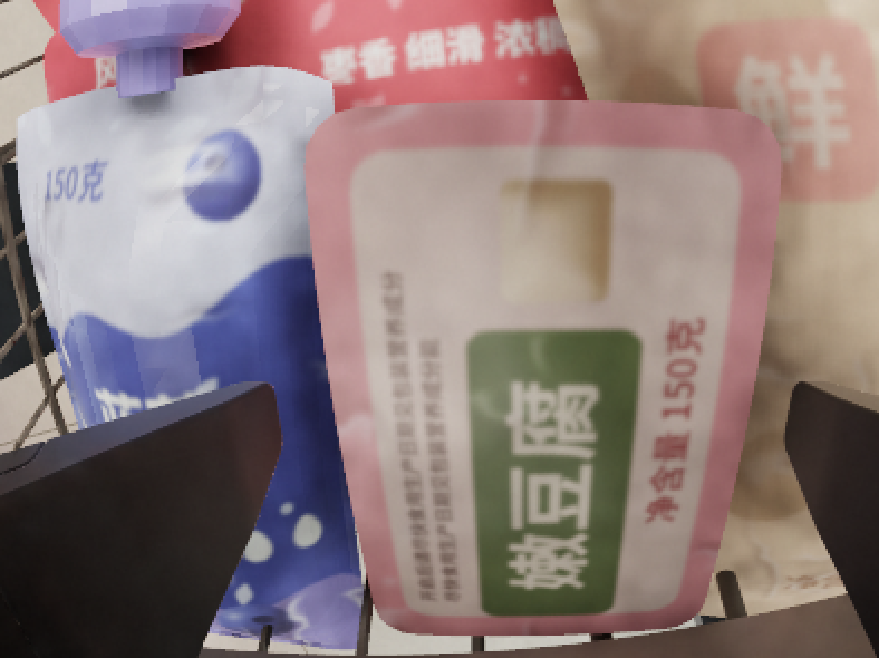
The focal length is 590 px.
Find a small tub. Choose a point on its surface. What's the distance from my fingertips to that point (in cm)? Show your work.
Where the fingertips would meet: at (536, 422), depth ~ 8.0 cm
Small tub: at (630, 239), depth ~ 7.3 cm
Ahead = object depth - fingertip depth = 7.3 - 8.0 = -0.7 cm
Right of the fingertips ~ 1.2 cm
Down from the fingertips ~ -2.4 cm
Straight-line distance = sqrt(ahead**2 + right**2 + down**2) = sqrt((-0.7)**2 + 1.2**2 + (-2.4)**2) = 2.8 cm
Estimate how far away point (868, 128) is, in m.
0.07
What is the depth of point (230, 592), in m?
0.10
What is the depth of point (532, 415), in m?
0.08
